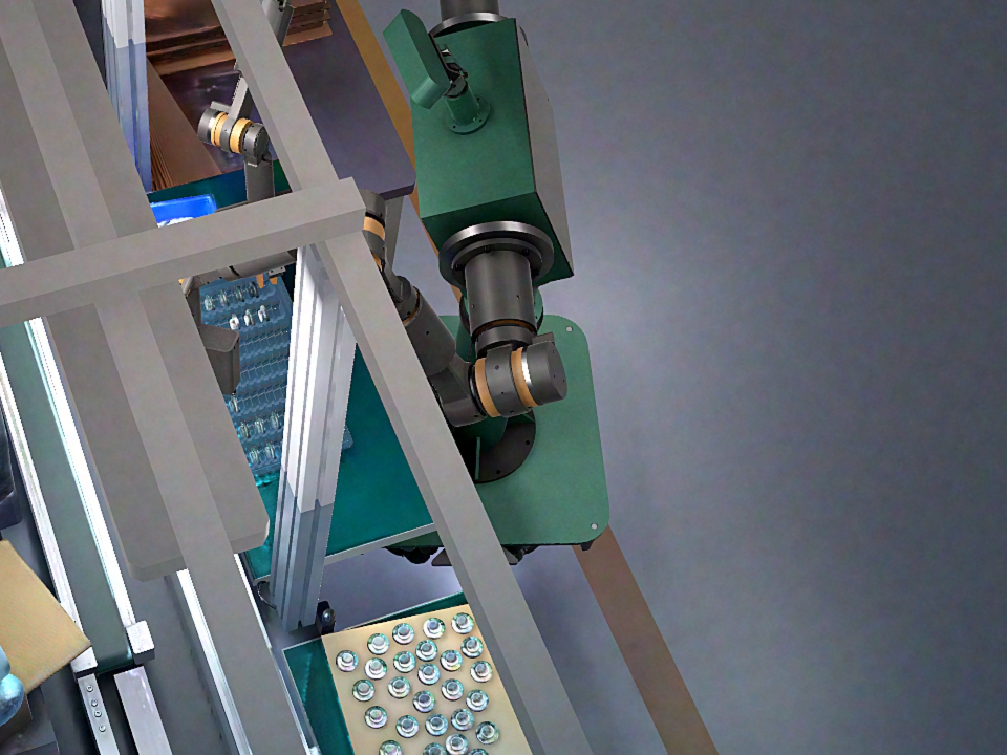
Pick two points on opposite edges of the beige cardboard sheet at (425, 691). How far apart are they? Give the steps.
Actual size ≈ 19.6 cm
Edges: (409, 616), (437, 743)
Size in the image = √((437 - 409)² + (743 - 616)²) = 130 px
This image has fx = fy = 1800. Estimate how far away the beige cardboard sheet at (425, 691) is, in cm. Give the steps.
Depth = focal length · actual size / size in the image = 1800 · 19.6 / 130 = 271.4 cm
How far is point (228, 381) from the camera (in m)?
2.582
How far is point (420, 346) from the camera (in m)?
2.371
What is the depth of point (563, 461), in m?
3.439
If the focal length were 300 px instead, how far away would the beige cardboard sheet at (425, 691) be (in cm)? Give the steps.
Depth = focal length · actual size / size in the image = 300 · 19.6 / 130 = 45.2 cm
